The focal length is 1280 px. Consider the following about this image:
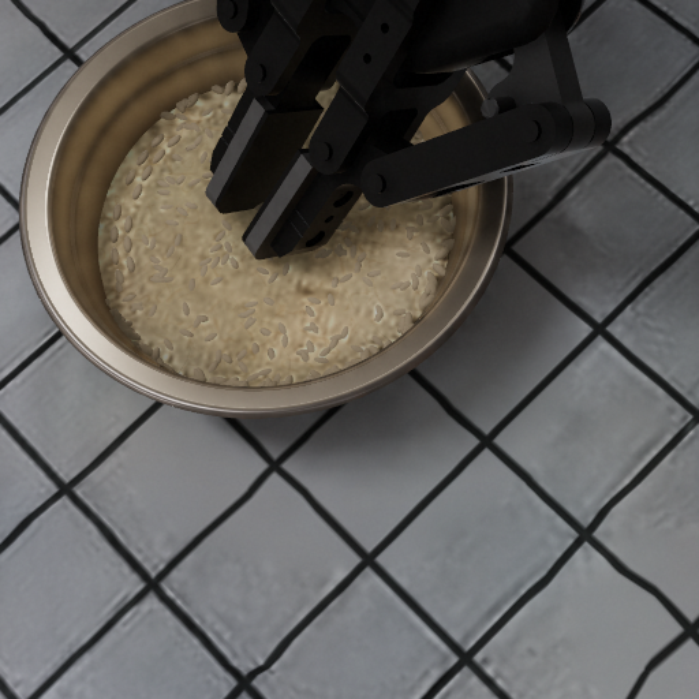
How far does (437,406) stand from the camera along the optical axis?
37.0 centimetres

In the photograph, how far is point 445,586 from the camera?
351mm

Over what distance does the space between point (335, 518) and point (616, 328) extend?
0.100 m

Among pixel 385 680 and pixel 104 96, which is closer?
pixel 385 680

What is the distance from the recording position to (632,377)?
37.0cm

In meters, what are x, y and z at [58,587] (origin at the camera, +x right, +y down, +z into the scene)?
(-0.082, 0.067, 0.358)

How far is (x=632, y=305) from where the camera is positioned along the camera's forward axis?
0.378 meters

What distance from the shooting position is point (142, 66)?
37.4 cm

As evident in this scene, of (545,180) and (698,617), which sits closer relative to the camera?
(698,617)

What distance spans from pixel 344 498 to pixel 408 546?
23mm

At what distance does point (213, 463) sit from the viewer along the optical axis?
0.368 metres

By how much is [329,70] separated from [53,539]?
6.00 inches

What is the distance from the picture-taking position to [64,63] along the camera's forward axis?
16.61 inches

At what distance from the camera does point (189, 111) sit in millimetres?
389

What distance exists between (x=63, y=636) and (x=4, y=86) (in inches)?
7.17

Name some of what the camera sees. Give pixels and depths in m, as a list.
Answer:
- metal bowl [119, 116]: 0.377 m

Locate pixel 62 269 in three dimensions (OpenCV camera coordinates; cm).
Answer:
(-7.8, -2.2, 34.6)

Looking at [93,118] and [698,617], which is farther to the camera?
[93,118]
